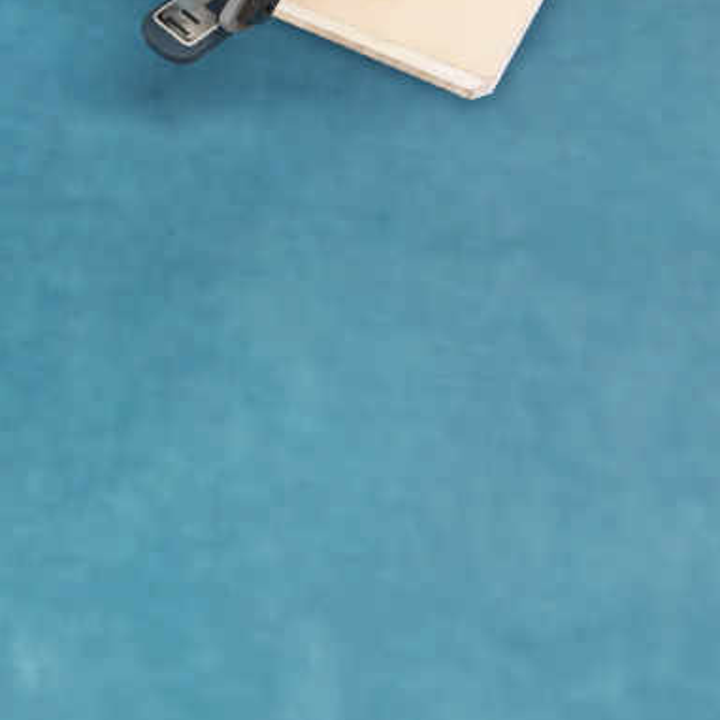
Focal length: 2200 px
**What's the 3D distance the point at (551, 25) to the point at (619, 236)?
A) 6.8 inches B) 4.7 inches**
B

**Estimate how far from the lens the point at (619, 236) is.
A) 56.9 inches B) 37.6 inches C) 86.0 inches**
B

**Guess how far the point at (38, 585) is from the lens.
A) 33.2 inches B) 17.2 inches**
A

